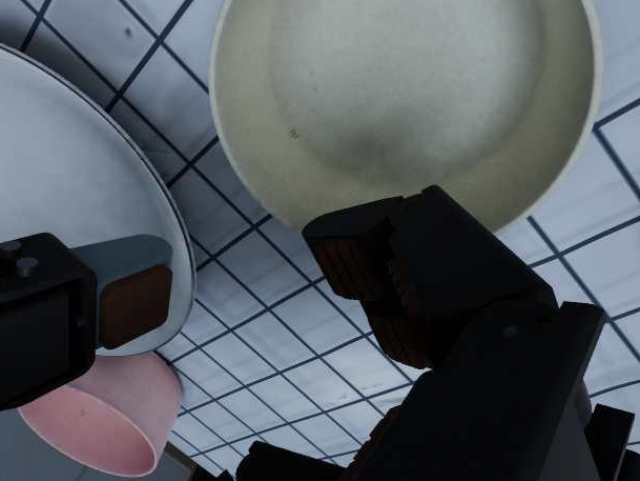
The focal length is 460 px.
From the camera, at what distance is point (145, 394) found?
0.306 metres

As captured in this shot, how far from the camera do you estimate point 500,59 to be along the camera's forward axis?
16.9cm

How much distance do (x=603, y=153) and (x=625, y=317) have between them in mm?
88

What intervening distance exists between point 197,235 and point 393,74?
13.9 cm

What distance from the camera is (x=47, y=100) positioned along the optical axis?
0.213 meters

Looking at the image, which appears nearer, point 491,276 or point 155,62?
point 491,276

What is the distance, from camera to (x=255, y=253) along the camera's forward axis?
0.841 ft

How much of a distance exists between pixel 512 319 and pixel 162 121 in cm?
19.9

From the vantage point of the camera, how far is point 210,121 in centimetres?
21.4

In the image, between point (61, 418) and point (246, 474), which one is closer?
point (246, 474)

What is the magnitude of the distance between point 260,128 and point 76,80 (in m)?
0.111

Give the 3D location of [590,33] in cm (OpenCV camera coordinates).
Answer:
(6.4, -4.9, 11.4)

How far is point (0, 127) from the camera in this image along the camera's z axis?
234 mm

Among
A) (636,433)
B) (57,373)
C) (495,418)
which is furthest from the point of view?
(636,433)

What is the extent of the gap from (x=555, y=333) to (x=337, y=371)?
0.831 feet

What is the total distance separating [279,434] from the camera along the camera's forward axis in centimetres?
36.3

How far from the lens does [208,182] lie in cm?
23.5

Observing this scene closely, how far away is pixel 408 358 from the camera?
0.125 meters

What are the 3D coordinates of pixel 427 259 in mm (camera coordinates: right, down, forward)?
(19, 3, 82)

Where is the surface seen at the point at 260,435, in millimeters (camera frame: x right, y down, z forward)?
(-48, 155, 370)

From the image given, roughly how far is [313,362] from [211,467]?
20.1 cm

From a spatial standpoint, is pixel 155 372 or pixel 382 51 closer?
pixel 382 51

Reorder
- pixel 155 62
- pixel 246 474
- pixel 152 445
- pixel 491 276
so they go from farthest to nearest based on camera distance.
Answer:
pixel 152 445 > pixel 155 62 > pixel 246 474 > pixel 491 276
